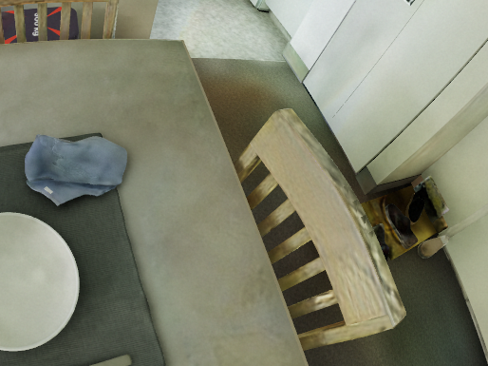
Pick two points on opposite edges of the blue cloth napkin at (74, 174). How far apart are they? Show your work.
True span ≈ 9.1 cm
Edge pixels: (74, 198), (76, 141)
Span in pixels = sqrt((76 - 74)^2 + (198 - 141)^2) = 57 px
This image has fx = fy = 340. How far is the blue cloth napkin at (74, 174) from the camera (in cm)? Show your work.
Distance from the camera = focal length * true span / span in pixels = 340 * 9.1 / 57 = 54.3 cm
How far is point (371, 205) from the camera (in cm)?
176.9
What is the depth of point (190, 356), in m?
0.435
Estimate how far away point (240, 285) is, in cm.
52.1
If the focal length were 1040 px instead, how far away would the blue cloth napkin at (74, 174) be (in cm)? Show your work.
Distance from the camera = focal length * true span / span in pixels = 1040 * 9.1 / 57 = 166.0 cm
